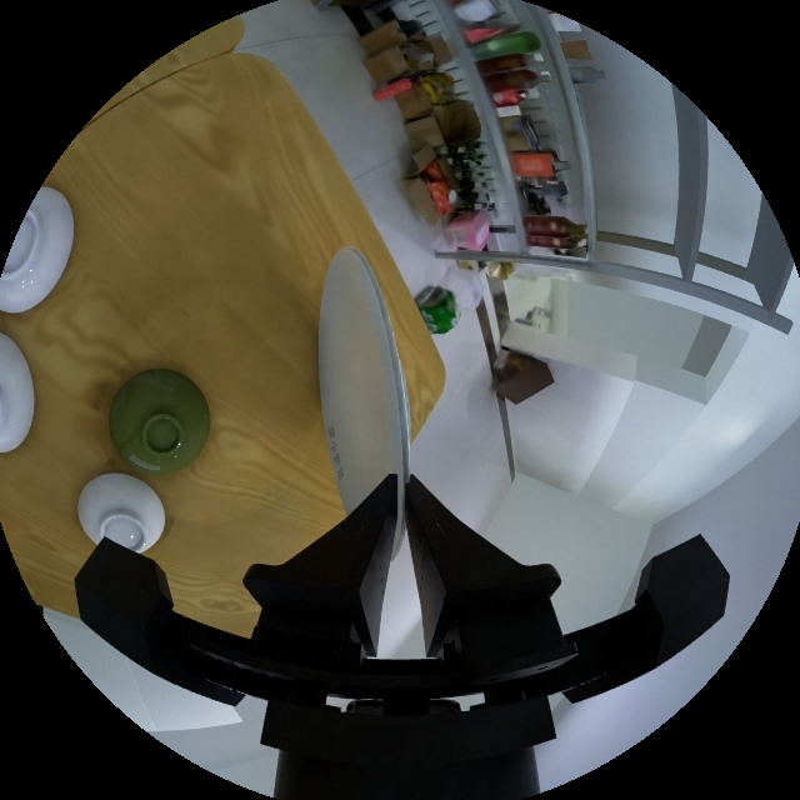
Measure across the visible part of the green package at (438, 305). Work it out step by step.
Physical size ≈ 24.5 cm
Edges: (433, 288), (447, 331)
Apparent size = √((447 - 433)² + (331 - 288)²) = 45 px
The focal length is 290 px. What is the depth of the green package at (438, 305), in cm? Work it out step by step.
Depth = focal length · physical size / apparent size = 290 · 24.5 / 45 = 157.9 cm
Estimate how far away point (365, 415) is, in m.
0.219
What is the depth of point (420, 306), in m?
1.519
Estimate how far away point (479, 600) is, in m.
0.051
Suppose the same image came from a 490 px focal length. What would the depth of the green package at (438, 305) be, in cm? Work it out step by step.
Depth = focal length · physical size / apparent size = 490 · 24.5 / 45 = 266.8 cm
